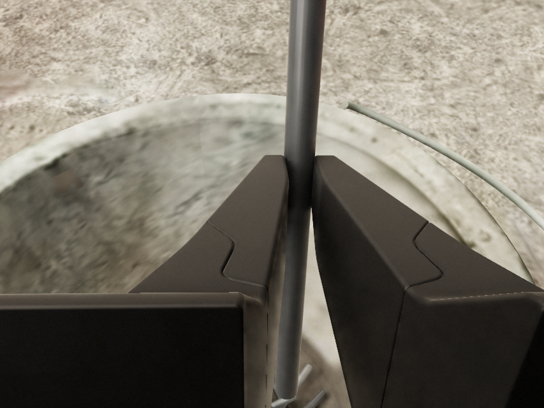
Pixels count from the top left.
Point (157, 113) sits 28.6 cm from the camera.
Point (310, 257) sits 37.2 cm from the camera.
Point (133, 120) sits 28.4 cm from the camera.
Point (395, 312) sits 6.6 cm from the camera.
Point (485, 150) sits 60.0 cm from the camera.
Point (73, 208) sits 31.2 cm from the camera.
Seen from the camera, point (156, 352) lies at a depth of 3.9 cm.
